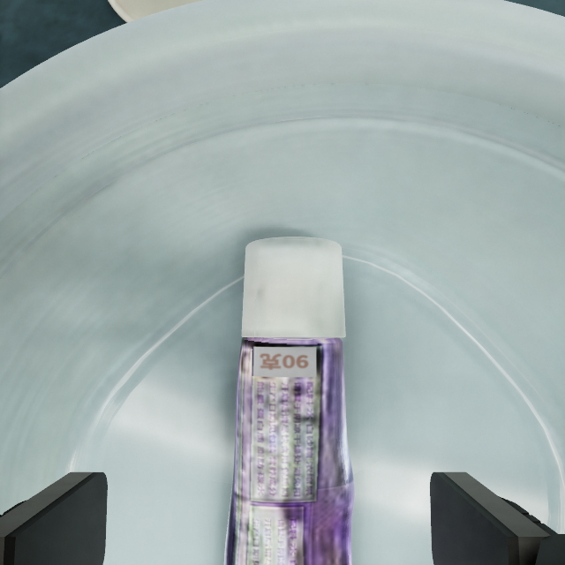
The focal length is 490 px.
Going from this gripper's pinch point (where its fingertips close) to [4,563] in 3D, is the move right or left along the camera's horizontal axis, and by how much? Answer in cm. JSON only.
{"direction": "left", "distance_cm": 3.7}

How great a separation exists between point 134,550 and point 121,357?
0.225 feet

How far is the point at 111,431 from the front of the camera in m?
0.179

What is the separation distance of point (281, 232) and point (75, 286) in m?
0.072

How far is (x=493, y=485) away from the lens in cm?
17.4

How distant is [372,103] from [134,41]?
56mm

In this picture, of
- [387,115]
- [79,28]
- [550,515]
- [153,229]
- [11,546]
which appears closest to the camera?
[11,546]

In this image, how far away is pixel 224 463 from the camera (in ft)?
0.576

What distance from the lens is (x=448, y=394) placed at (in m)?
0.178

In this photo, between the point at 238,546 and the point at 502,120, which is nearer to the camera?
the point at 502,120

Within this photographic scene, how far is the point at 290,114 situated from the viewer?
0.122 m

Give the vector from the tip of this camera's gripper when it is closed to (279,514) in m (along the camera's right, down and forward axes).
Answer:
(0.002, 0.021, 0.045)

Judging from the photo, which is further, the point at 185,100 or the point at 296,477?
the point at 296,477

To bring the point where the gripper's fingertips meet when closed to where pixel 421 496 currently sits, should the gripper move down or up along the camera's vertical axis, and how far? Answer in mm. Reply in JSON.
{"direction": "down", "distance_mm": 24}

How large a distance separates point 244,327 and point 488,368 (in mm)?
94

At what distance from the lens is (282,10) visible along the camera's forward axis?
98 millimetres

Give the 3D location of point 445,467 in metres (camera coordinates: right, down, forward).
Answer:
(0.059, 0.067, 0.175)

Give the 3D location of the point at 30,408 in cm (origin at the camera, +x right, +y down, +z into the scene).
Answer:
(-8.1, 4.0, 15.6)

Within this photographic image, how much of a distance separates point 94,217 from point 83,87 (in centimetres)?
3.8

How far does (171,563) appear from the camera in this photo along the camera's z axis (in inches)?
6.80

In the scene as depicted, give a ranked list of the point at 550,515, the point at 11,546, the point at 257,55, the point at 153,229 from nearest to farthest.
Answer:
the point at 11,546, the point at 257,55, the point at 153,229, the point at 550,515

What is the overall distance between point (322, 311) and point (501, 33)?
0.277ft

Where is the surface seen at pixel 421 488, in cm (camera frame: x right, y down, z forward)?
(5.0, 7.4, 17.4)

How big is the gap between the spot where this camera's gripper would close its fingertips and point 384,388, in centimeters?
8.2

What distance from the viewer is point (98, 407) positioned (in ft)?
0.593

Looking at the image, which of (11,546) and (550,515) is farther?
(550,515)

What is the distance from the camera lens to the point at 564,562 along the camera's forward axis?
6.1 cm
